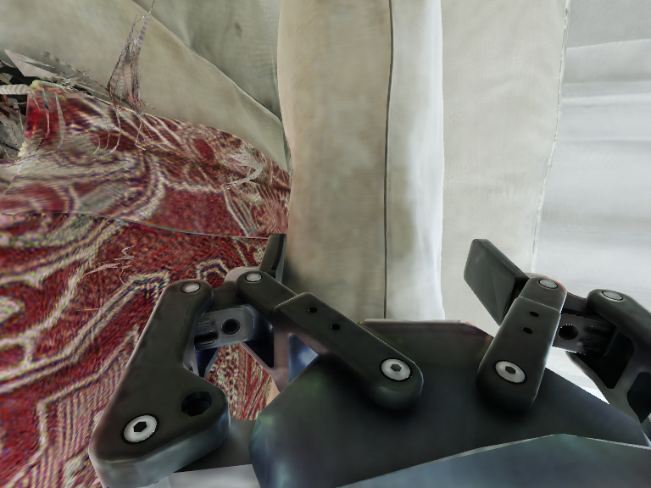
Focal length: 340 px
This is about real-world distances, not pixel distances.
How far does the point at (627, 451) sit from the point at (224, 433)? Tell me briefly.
About 2.6 inches apart.
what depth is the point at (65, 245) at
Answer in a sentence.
It's roughly 4.0 inches from the lens.
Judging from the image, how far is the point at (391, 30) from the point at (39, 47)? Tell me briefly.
Just about 4.7 inches.
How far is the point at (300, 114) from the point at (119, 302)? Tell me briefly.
Just about 3.8 inches.
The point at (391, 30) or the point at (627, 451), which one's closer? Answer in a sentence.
The point at (627, 451) sits closer.
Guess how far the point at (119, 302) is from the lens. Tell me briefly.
Looks like 4.9 inches.
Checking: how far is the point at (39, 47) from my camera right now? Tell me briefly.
Roughly 4.5 inches from the viewpoint.
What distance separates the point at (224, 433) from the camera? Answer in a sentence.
It's 2.8 inches away.
